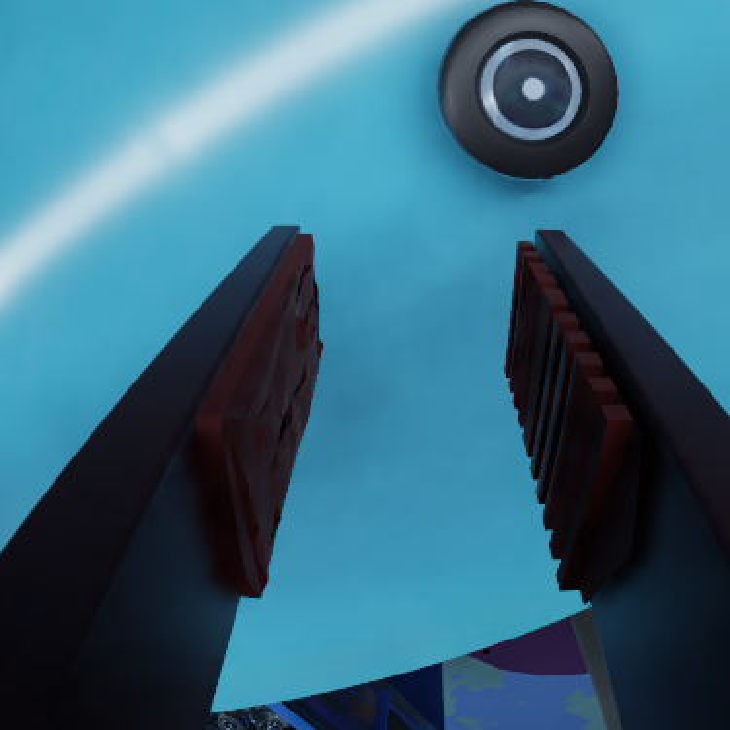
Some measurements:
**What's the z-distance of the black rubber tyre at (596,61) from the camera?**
~0.091 metres

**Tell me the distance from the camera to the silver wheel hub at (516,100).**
~0.096 metres

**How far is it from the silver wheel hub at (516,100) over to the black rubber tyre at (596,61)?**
~0.018 metres

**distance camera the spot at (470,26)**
~0.092 metres

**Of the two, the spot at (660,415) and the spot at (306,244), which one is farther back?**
the spot at (306,244)

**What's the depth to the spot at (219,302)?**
~0.055 metres

